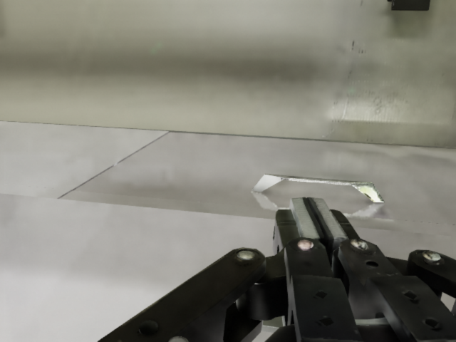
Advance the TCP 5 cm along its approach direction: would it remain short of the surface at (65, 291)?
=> no
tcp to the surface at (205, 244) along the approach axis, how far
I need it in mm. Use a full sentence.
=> The surface at (205, 244) lies ahead of the gripper tips, along the gripper axis, by 88 mm.
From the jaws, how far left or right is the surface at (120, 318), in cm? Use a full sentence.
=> Centering the tool tip on the surface at (120, 318) calls for a sideways translation of 8 cm to the left.
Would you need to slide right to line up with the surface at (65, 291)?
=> no
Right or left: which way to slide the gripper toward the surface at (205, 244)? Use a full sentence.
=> The lateral correction needed for the surface at (205, 244) is to the left.
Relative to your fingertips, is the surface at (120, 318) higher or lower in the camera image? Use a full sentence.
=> In the camera image, the surface at (120, 318) appears lower than the fingertips.
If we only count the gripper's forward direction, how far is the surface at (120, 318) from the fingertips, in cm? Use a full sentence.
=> The forward distance from the fingertips along the approach axis to the surface at (120, 318) is 1 cm.
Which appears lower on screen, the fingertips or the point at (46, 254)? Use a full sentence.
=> In the picture, the point at (46, 254) appears lower than the fingertips.
